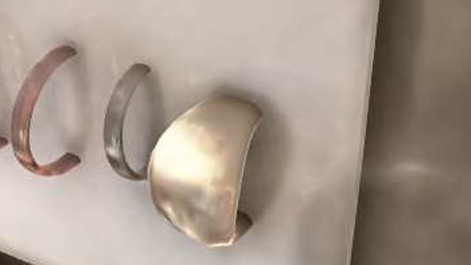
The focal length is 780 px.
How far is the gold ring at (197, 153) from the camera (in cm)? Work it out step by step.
Physical size ≈ 1.9 cm
Opposite edges: (195, 240), (209, 98)
Size in pixels = √((209 - 195)² + (240 - 98)²) = 143 px
Depth = focal length × physical size / size in pixels = 780 × 1.9 / 143 = 10.4 cm
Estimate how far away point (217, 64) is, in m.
0.110
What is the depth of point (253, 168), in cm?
11.3
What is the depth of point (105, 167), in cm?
13.0
